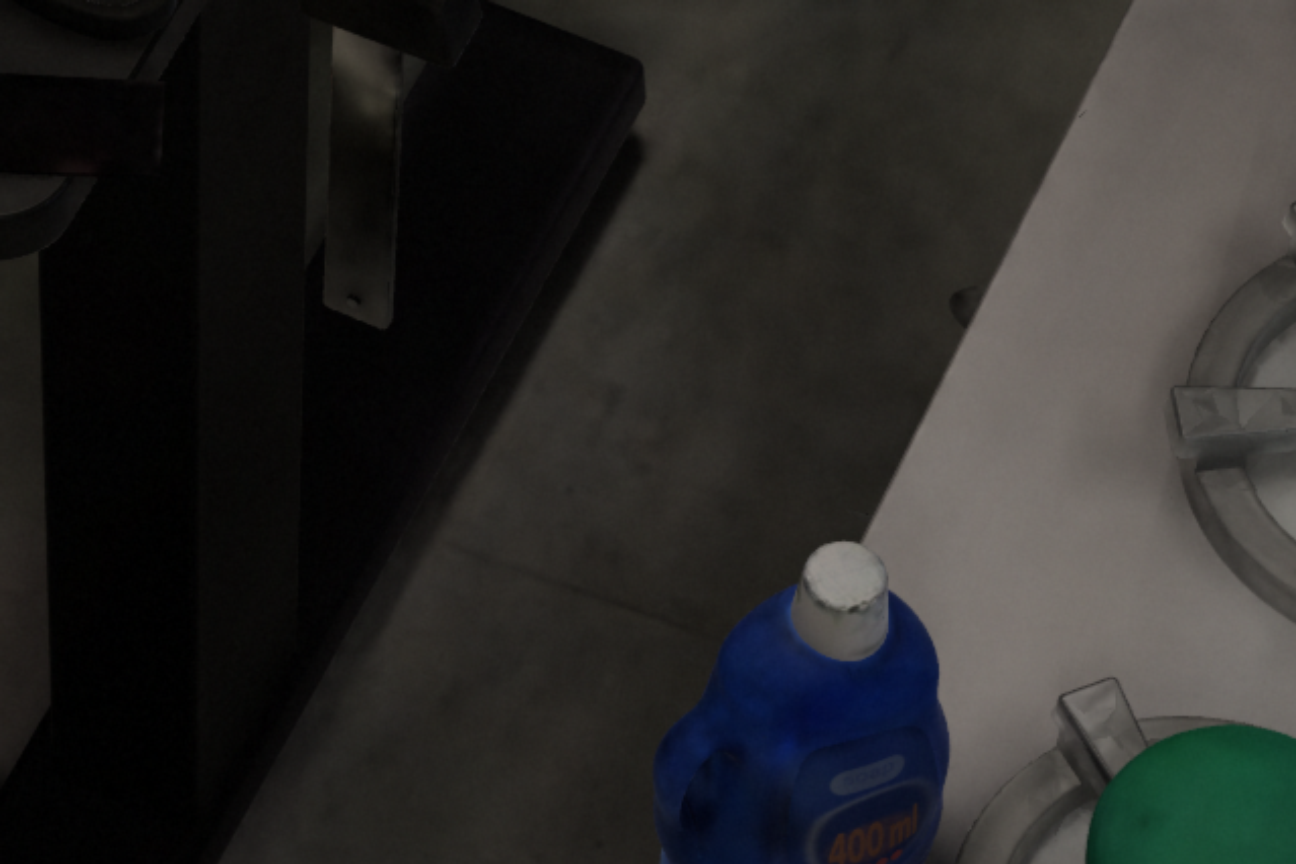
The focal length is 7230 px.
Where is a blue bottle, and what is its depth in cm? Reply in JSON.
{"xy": [842, 824], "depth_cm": 175.3}
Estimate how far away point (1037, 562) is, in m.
1.866
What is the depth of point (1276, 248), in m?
1.930
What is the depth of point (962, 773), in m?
1.828
